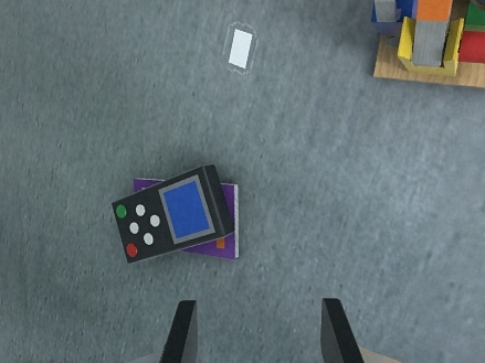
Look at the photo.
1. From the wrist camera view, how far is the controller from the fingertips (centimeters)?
18.7cm away.
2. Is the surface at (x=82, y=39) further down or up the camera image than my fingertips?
The surface at (x=82, y=39) is further up in the camera image.
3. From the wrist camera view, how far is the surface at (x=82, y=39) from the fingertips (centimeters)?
36.6cm away.
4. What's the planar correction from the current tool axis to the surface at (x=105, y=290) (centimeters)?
The sideways and vertical offset from the gripper's axis to the surface at (x=105, y=290) is 15.5cm to the left and 13.7cm down.
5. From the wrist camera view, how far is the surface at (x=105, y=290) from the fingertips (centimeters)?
31.4cm away.
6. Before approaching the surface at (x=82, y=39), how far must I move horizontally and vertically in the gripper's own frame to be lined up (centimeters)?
Move the gripper 18.3cm to the left and 12.2cm up.
